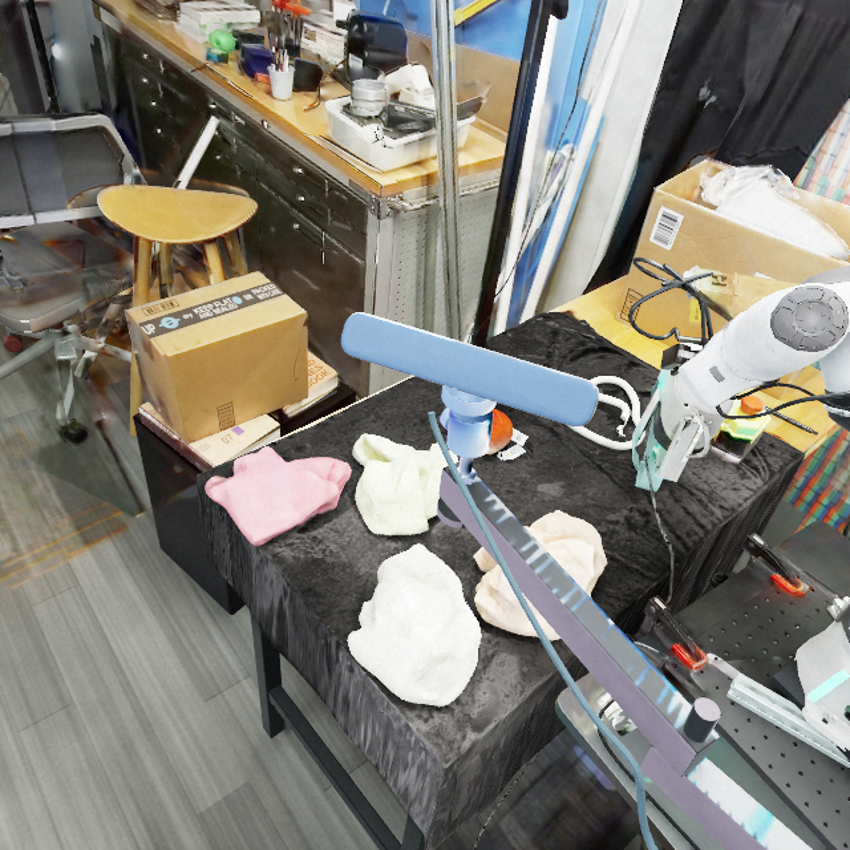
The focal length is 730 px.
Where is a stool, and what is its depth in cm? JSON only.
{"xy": [162, 205], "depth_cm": 206.7}
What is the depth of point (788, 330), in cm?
74.3
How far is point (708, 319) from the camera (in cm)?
90.2
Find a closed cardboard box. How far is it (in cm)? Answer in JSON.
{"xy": [205, 356], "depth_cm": 156.5}
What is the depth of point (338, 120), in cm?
196.5
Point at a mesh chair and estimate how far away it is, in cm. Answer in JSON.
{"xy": [71, 149], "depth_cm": 195.2}
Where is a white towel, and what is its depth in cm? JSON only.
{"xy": [407, 646], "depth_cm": 92.0}
